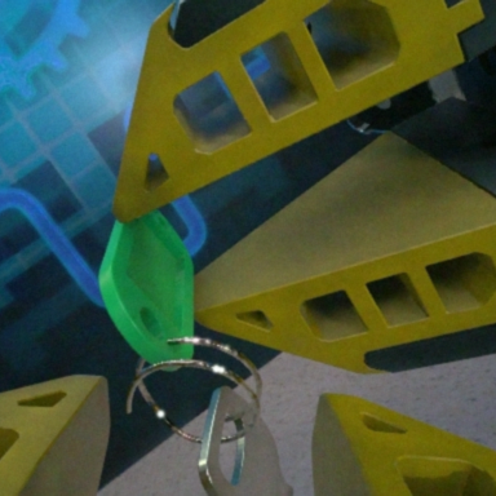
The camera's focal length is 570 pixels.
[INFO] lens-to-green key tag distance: 4.4 inches
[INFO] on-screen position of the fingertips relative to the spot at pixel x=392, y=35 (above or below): below
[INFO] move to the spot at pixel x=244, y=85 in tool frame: right by 0.2 inches, then up by 2.0 inches, then forward by 0.5 inches
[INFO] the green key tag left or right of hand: left
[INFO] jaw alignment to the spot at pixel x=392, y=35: right by 1.0 inches, then up by 2.3 inches
